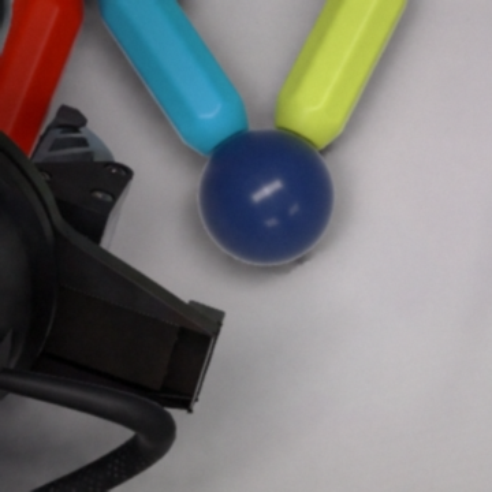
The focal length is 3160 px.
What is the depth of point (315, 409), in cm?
81.0
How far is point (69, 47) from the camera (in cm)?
80.3
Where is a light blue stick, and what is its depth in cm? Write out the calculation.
Pixel: (170, 45)
Edge pixels: (144, 84), (204, 44)
Size in pixels = sqrt((204 - 144)^2 + (84 - 44)^2) = 72 px
Actual size: about 1.8 cm
Depth = focal length * actual size / size in pixels = 3160 * 1.8 / 72 = 79.0 cm
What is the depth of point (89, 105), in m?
0.822
